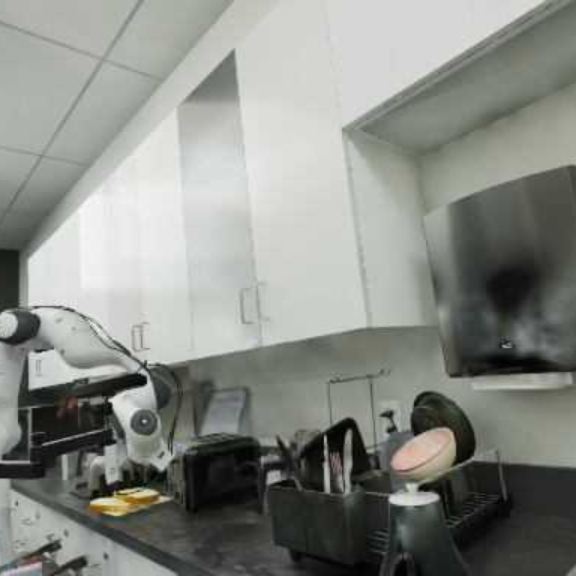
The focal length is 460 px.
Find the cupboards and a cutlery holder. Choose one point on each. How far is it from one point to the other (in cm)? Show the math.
Cupboards: pixel (213, 320), depth ~ 150.6 cm
Cutlery holder: pixel (318, 513), depth ~ 82.3 cm
Difference in the image plane ~ 45.2 cm
Depth difference = 150.6 - 82.3 = 68.3 cm
Total distance = sqrt(difference in the image plane**2 + depth difference**2) = sqrt(45.2**2 + 68.3**2) = 81.9 cm
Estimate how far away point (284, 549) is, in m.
1.00
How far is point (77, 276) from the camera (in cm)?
256.8
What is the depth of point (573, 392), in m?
1.01
